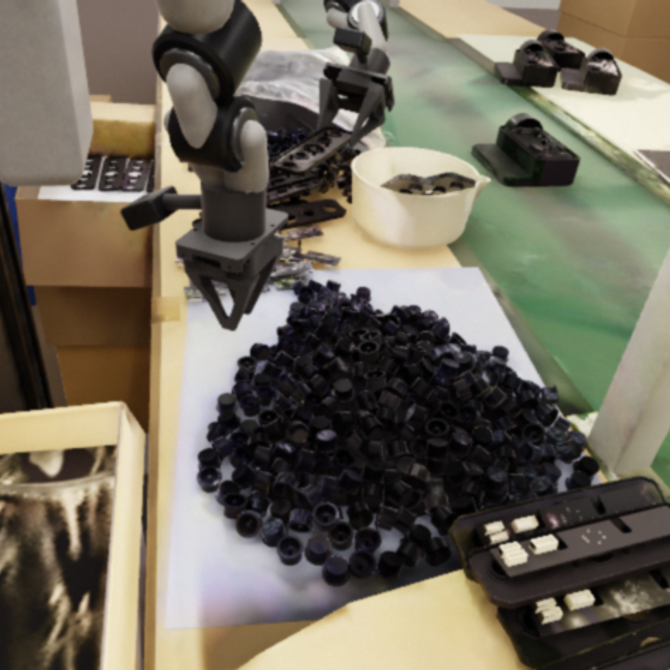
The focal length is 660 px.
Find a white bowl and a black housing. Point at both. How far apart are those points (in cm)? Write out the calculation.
White bowl: at (414, 212), depth ≈ 86.6 cm
Black housing: at (532, 167), depth ≈ 111.1 cm
Gap across the image ≈ 26.5 cm
Depth gap = 111.1 - 86.6 = 24.5 cm
Total distance = sqrt(gap across the image^2 + depth gap^2) = sqrt(26.5^2 + 24.5^2) = 36.1 cm
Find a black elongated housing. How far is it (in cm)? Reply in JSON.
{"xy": [559, 568], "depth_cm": 45.4}
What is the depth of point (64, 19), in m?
0.656
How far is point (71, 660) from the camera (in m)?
0.404
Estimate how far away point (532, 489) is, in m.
0.547
